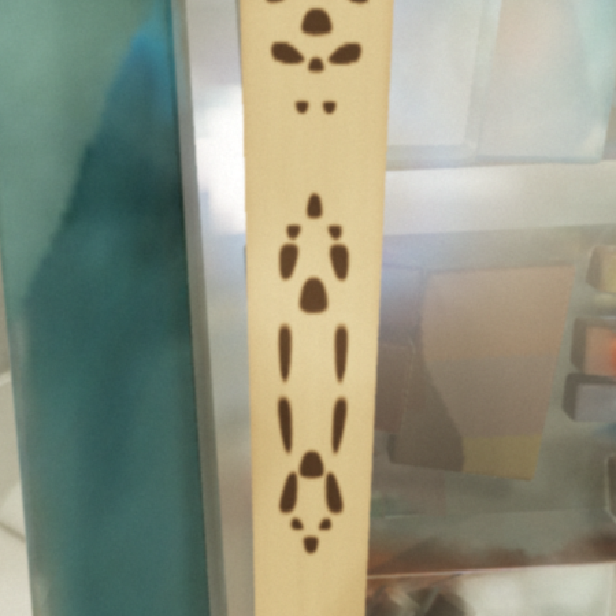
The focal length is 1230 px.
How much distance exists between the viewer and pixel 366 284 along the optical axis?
0.165 metres

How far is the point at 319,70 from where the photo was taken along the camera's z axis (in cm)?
16.1

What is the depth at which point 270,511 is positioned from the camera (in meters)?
0.170

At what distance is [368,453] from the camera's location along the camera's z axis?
0.169 meters

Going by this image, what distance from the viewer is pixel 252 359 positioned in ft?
0.547

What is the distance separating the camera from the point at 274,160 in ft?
0.535

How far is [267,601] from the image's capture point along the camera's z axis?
6.76 inches

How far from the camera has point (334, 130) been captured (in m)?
0.162
